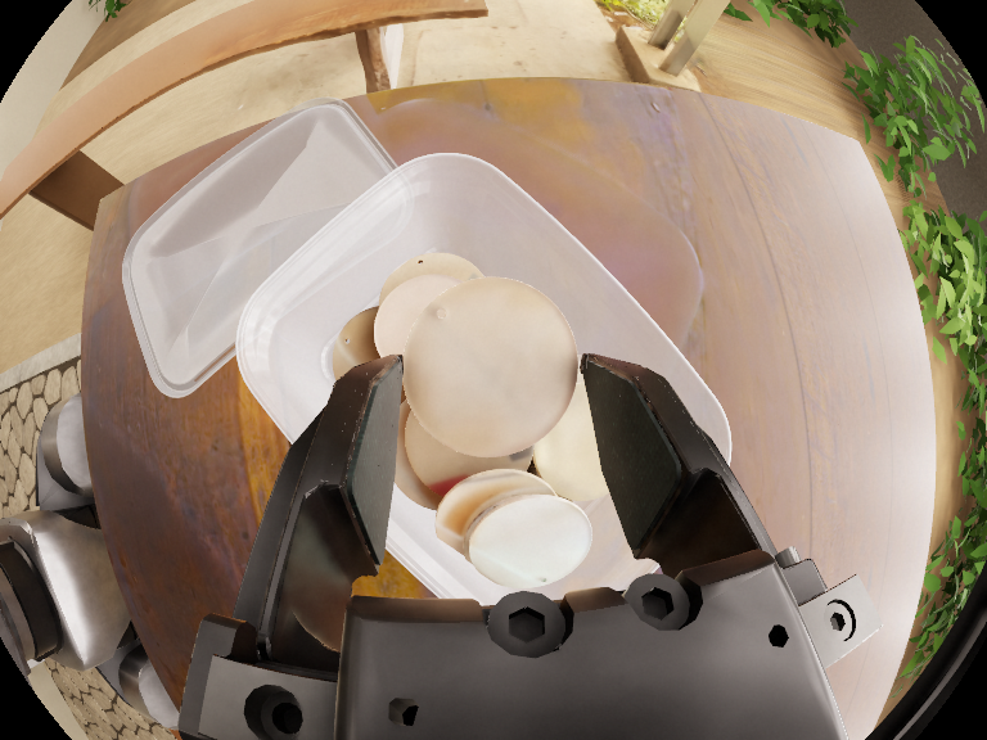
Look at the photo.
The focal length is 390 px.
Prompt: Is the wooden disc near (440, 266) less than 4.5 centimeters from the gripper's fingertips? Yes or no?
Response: no

